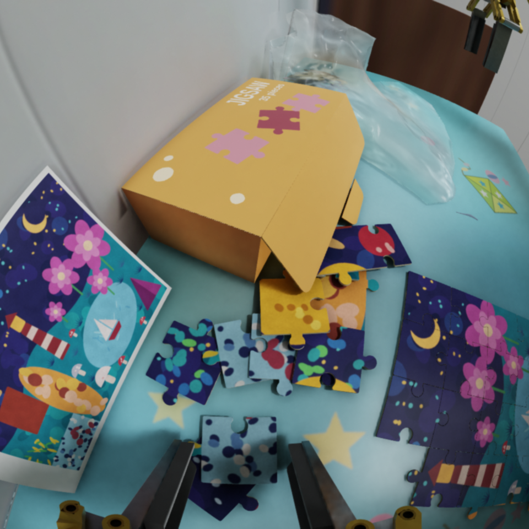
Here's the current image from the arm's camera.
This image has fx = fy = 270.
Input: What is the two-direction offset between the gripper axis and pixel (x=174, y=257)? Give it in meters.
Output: Left by 0.056 m / up by 0.125 m.
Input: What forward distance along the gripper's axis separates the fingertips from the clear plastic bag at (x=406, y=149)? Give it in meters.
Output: 0.103 m.
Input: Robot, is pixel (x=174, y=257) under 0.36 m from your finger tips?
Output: Yep.
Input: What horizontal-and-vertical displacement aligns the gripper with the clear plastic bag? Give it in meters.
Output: Right by 0.189 m / up by 0.258 m.
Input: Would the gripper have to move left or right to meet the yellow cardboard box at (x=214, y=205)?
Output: Left.
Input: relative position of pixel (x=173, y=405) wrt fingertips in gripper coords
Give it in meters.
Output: Left by 0.045 m / up by 0.021 m / forward by 0.025 m.
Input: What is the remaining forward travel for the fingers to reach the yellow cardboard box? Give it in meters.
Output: 0.015 m.
